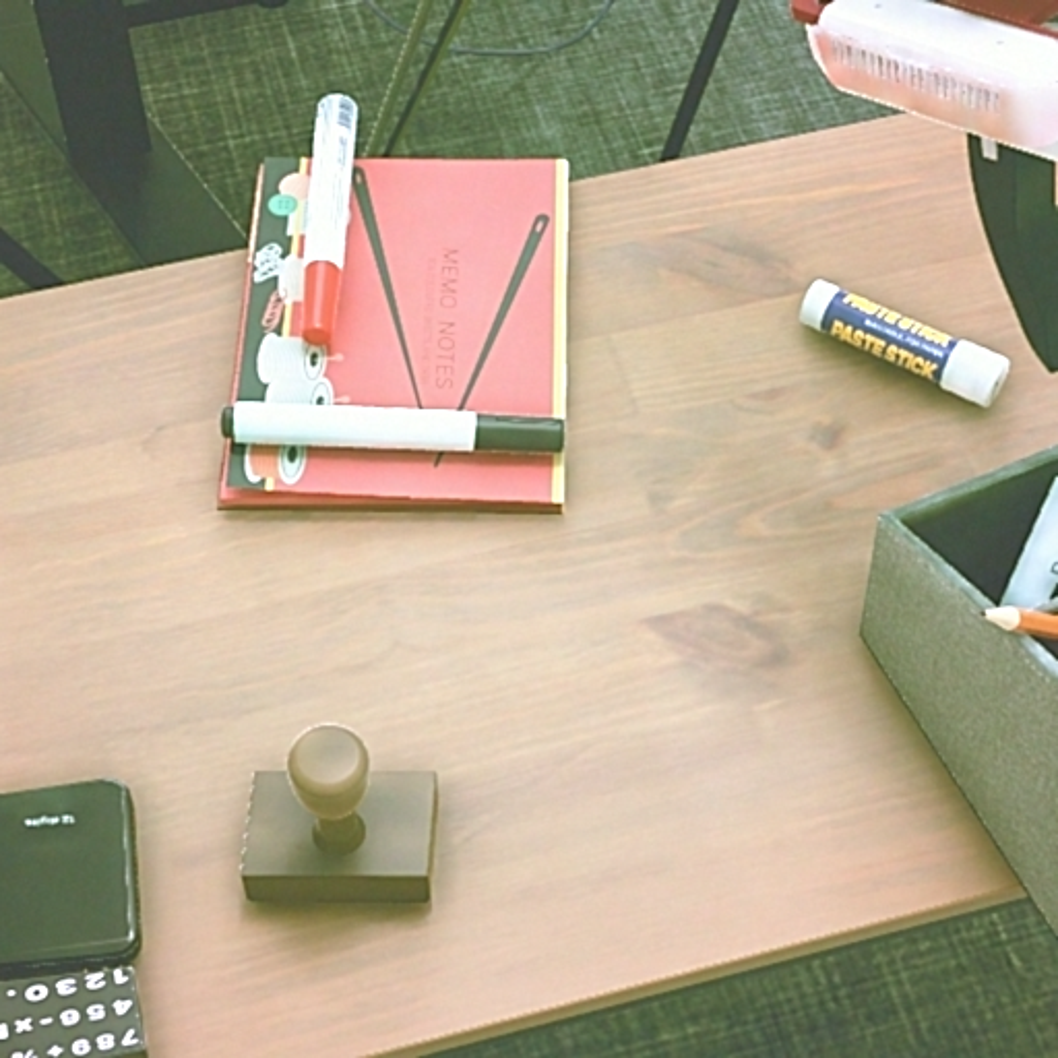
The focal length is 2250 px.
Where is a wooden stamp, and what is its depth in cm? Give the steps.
Location: (333, 837)
Opposite edges: (248, 810), (437, 816)
Size in pixels = sqrt((437 - 248)^2 + (816 - 810)^2) = 189 px
True size ≈ 6.5 cm
Distance = focal length * true size / size in pixels = 2250 * 6.5 / 189 = 77.4 cm
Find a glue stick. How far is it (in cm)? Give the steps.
Location: (893, 339)
Opposite edges: (806, 298), (948, 361)
Size in pixels = sqrt((948 - 806)^2 + (361 - 298)^2) = 155 px
True size ≈ 6.3 cm
Distance = focal length * true size / size in pixels = 2250 * 6.3 / 155 = 91.5 cm
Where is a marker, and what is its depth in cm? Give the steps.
Location: (457, 426)
Opposite edges: (219, 421), (472, 432)
Size in pixels = sqrt((472 - 219)^2 + (432 - 421)^2) = 253 px
True size ≈ 9.6 cm
Distance = focal length * true size / size in pixels = 2250 * 9.6 / 253 = 85.4 cm
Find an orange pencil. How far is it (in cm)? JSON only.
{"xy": [1009, 620], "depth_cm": 69.7}
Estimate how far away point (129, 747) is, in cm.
80.9
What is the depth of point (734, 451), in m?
0.883
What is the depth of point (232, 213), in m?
1.970
